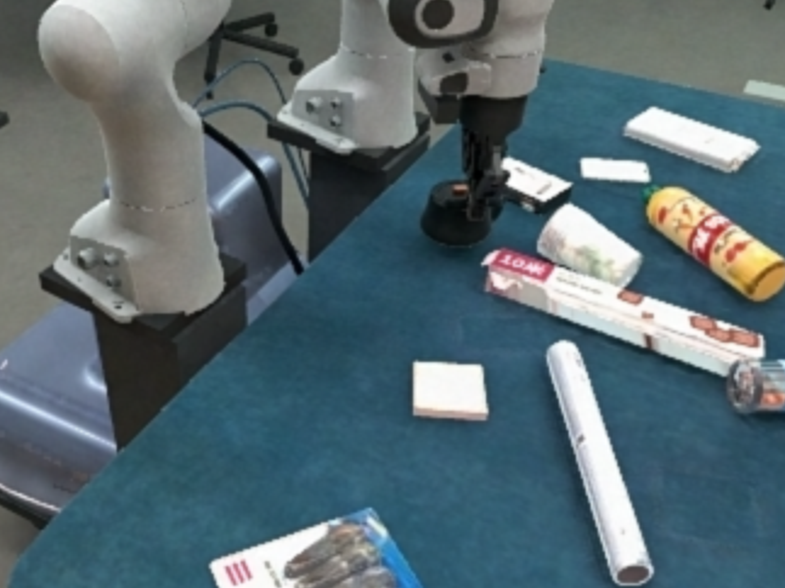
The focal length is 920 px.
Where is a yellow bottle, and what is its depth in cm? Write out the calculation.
Position in the image: (725, 246)
Edges: (651, 197), (780, 287)
Apparent size = √((780 - 651)² + (287 - 197)²) = 157 px
Actual size ≈ 20.5 cm
Distance from the camera = focal length · actual size / apparent size = 920 · 20.5 / 157 = 120.1 cm
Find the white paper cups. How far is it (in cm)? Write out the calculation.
Position in the image: (577, 227)
Edges: (547, 223), (634, 275)
Apparent size = √((634 - 547)² + (275 - 223)²) = 101 px
Actual size ≈ 12.8 cm
Distance from the camera = focal length · actual size / apparent size = 920 · 12.8 / 101 = 116.6 cm
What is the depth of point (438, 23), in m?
0.931
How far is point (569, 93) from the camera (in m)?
1.584
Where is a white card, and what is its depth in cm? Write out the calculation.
Position in the image: (625, 173)
Edges: (581, 167), (648, 172)
Apparent size = √((648 - 581)² + (172 - 167)²) = 67 px
Actual size ≈ 9.9 cm
Distance from the camera = focal length · actual size / apparent size = 920 · 9.9 / 67 = 135.9 cm
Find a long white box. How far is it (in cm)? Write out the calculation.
Position in the image: (628, 319)
Edges: (613, 335), (629, 291)
Apparent size = √((629 - 613)² + (335 - 291)²) = 47 px
Actual size ≈ 5.4 cm
Distance from the camera = focal length · actual size / apparent size = 920 · 5.4 / 47 = 105.7 cm
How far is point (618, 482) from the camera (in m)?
0.882
